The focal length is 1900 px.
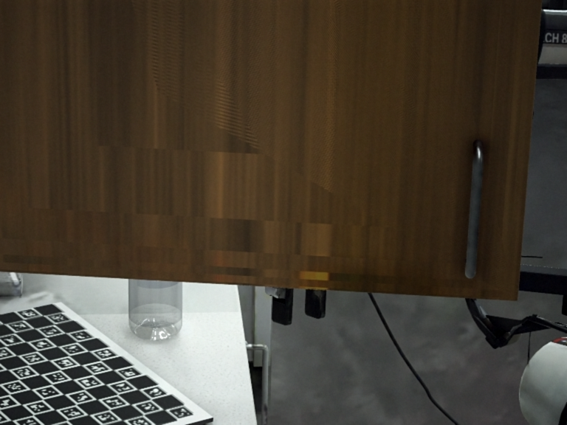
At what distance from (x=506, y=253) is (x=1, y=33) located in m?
0.437

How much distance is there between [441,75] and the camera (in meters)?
1.467

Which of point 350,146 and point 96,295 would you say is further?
point 96,295

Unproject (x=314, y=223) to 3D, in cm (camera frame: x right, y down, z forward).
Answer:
(2.5, 0.9, 152.6)

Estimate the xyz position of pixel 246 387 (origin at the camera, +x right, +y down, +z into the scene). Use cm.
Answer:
(-4.8, 22.4, 241.7)

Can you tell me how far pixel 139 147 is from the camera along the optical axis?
1512 mm

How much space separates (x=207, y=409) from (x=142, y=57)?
0.955 m

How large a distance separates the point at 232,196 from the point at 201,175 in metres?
0.031

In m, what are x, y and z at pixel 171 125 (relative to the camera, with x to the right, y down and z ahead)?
(-0.089, -0.069, 1.502)

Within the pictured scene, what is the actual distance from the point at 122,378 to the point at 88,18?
1007mm

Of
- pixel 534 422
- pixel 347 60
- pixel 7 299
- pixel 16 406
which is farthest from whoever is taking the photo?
pixel 7 299

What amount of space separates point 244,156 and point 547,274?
743 millimetres

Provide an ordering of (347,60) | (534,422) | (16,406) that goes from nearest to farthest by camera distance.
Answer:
(347,60), (534,422), (16,406)

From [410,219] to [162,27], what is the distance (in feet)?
0.823

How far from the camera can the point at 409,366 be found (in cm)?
228.9

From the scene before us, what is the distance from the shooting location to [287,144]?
150.1cm

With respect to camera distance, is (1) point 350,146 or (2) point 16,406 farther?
(2) point 16,406

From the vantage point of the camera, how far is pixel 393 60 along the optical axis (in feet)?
4.808

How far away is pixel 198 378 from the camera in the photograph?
7.995 ft

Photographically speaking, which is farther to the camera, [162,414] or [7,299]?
[7,299]

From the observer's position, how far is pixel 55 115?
150.7 centimetres

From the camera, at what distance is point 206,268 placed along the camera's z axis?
1550mm

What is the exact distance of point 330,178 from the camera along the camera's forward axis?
1509mm
